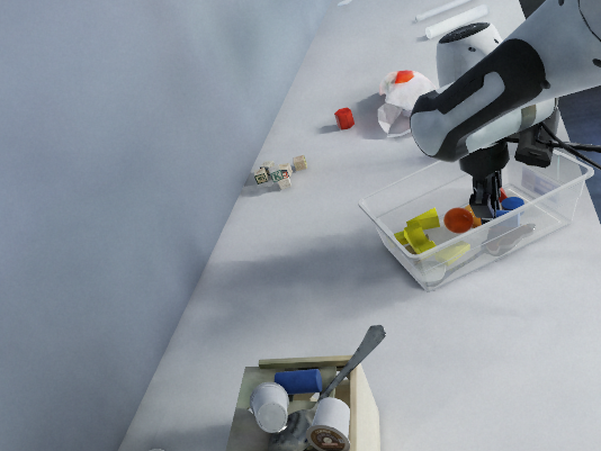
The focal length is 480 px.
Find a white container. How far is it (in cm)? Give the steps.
Position in the image: (331, 436)
Opposite edges: (309, 426), (348, 426)
Span in pixels = 348 - 309 = 39 px
True span ≈ 4.6 cm
Distance = focal length · true span / span in pixels = 480 · 4.6 / 39 = 56.6 cm
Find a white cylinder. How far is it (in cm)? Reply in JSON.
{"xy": [431, 33], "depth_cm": 162.7}
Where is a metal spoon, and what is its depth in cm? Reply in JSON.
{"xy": [297, 441], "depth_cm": 57.6}
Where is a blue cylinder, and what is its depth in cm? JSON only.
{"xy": [313, 379], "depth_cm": 60.7}
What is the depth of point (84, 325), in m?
0.78
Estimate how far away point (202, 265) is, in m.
1.11
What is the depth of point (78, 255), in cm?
77.8
